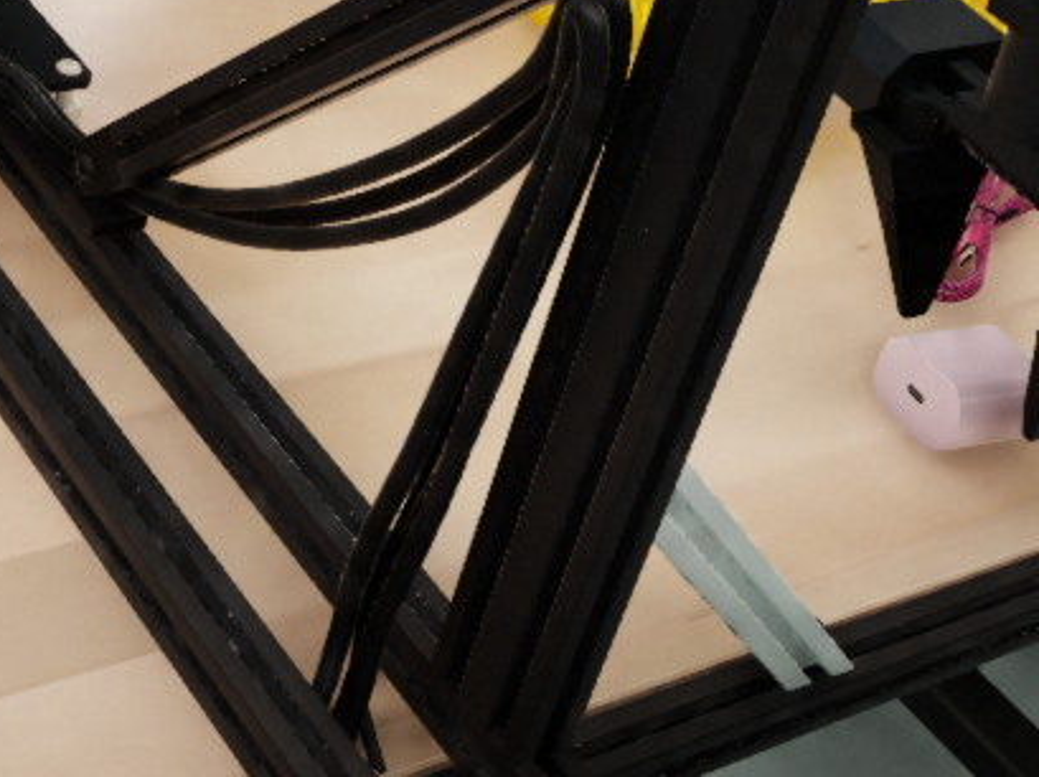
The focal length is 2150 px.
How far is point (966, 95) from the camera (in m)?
0.701
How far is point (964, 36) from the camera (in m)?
0.743
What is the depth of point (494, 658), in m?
0.554
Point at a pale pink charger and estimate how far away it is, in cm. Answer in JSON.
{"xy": [966, 387], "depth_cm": 73.6}
